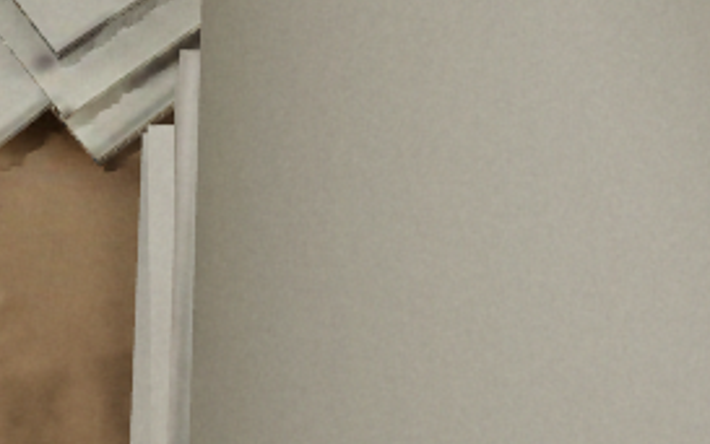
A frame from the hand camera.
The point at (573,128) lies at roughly 12 cm from the camera.
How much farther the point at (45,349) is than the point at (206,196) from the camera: 12 cm.
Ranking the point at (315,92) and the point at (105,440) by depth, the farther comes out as the point at (105,440).
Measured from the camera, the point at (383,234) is 11 cm away.
